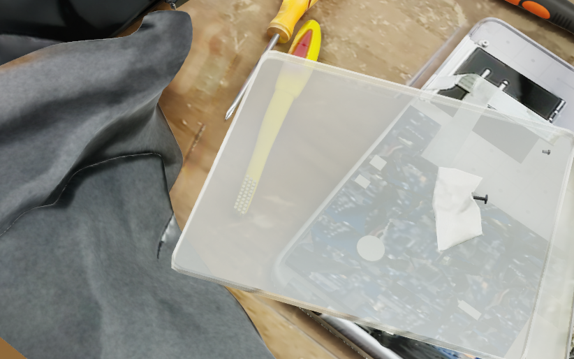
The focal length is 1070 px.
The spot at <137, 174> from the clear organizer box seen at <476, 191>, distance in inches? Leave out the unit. 7.1
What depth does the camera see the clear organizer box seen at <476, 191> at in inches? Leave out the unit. 22.7
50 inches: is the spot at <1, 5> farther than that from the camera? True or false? False
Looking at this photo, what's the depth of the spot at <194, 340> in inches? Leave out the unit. 19.6
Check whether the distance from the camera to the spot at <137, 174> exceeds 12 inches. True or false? True
